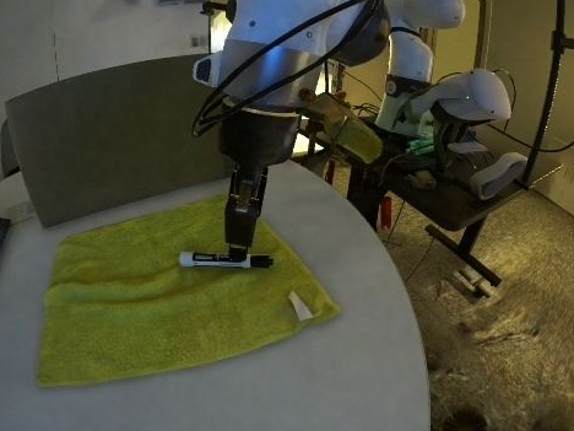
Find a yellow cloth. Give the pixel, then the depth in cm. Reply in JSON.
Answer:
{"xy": [102, 294], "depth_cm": 27.6}

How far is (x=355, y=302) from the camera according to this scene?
301mm

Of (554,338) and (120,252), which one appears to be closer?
(120,252)

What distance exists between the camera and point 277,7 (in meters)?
0.156

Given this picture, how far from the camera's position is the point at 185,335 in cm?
25.0

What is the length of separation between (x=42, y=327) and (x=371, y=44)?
1.670 ft

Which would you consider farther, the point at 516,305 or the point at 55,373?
the point at 516,305

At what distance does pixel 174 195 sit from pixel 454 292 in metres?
1.368

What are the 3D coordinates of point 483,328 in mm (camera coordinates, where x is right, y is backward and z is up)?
(945, -987, -537)

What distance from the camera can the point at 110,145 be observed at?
0.411 m

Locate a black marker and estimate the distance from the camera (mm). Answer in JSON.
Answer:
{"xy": [212, 262], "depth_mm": 325}

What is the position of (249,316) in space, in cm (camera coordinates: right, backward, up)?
(-4.0, -27.7, -10.8)

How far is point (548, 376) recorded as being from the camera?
68.0cm

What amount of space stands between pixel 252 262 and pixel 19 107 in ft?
1.567

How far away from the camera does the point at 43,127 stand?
0.318 meters

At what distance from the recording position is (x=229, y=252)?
0.301 m

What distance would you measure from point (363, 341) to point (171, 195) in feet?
1.417

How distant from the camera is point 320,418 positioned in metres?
0.187

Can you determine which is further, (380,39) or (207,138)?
(207,138)
